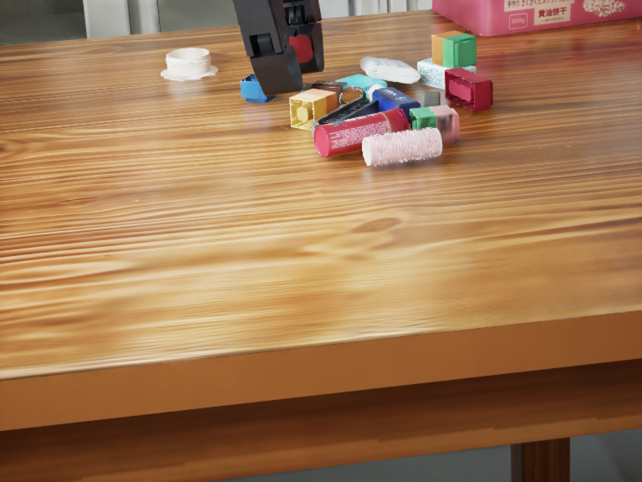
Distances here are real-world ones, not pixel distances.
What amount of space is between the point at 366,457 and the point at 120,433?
196 mm

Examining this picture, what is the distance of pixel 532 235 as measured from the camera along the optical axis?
134.2 cm

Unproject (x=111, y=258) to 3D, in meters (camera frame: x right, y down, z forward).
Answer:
(-0.175, 0.015, 1.342)

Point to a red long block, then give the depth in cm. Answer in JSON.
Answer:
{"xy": [459, 82], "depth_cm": 170.1}

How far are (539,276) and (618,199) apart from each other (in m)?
0.188

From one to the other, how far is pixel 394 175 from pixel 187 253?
25.2cm

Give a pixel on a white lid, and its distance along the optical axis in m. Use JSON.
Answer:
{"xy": [199, 64], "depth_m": 1.858}

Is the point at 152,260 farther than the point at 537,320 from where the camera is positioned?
Yes

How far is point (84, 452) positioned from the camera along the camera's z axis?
124.1cm

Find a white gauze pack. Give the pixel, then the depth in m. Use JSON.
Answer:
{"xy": [403, 75], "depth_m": 1.753}

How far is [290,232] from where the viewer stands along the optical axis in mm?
1379

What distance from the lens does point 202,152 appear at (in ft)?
5.246

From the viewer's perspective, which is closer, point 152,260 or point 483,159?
point 152,260

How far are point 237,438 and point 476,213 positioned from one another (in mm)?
302

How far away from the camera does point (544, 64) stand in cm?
184.1

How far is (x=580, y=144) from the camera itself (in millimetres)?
1561

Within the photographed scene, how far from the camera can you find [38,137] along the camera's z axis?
65.97 inches

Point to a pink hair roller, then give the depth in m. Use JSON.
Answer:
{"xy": [379, 151], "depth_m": 1.515}

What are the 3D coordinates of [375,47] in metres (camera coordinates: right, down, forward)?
(0.066, -0.235, 1.953)

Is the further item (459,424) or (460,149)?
(460,149)

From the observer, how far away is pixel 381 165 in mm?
1533

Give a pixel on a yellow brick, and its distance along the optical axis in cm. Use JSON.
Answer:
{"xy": [310, 106], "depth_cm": 164.8}
